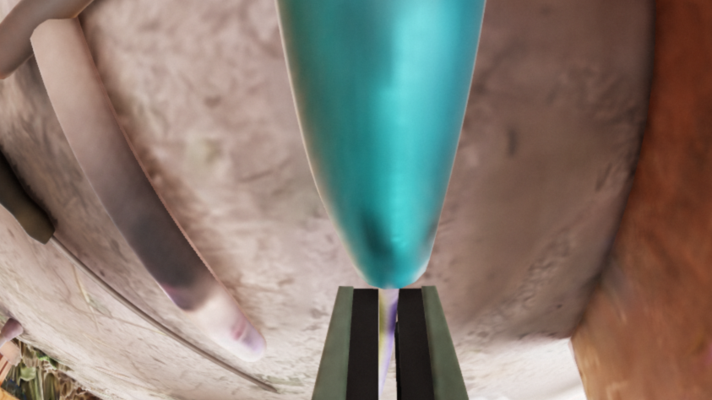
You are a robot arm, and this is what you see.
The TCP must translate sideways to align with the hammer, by 0.12 meters left.
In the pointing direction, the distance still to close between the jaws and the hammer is 0.03 meters.
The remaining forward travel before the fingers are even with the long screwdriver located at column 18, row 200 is 0.04 meters.
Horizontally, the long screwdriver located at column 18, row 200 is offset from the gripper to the left.
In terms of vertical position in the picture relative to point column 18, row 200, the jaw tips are further down.
